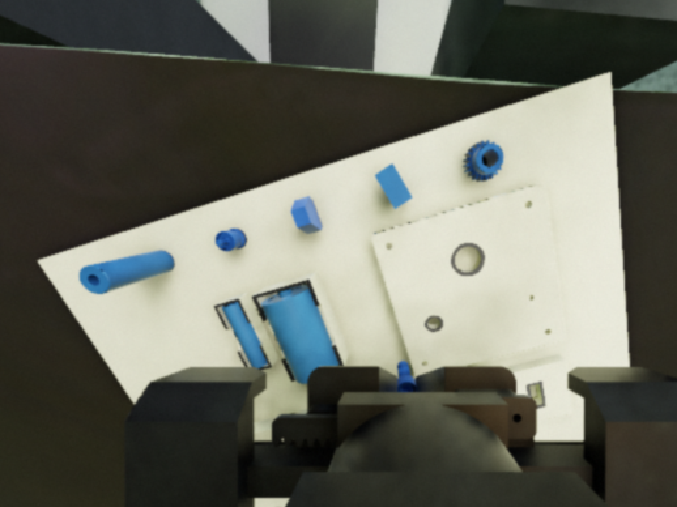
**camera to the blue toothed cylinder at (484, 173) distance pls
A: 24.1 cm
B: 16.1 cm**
B: 16.1 cm

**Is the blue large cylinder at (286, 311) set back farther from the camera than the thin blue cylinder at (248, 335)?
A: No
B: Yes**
A: No

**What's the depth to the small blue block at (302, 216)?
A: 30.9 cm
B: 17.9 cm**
B: 17.9 cm

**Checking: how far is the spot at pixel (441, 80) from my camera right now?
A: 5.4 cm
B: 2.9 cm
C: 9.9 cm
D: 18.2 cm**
D: 18.2 cm

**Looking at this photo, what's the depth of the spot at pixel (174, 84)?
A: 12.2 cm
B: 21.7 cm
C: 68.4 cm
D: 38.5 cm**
B: 21.7 cm

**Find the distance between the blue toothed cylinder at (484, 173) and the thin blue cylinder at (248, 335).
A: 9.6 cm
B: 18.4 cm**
B: 18.4 cm

